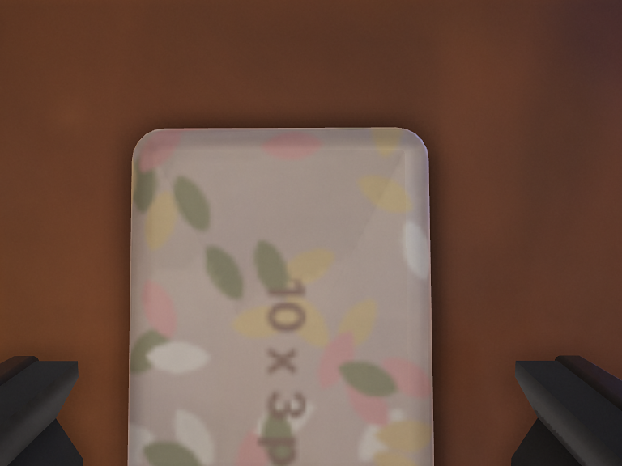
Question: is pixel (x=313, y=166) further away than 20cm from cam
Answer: no

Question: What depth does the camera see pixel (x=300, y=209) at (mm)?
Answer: 109

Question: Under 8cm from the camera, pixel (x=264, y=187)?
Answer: no

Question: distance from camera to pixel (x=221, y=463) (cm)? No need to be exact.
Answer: 11

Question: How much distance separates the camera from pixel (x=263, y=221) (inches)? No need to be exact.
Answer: 4

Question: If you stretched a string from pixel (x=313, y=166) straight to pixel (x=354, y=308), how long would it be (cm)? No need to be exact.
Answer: 3

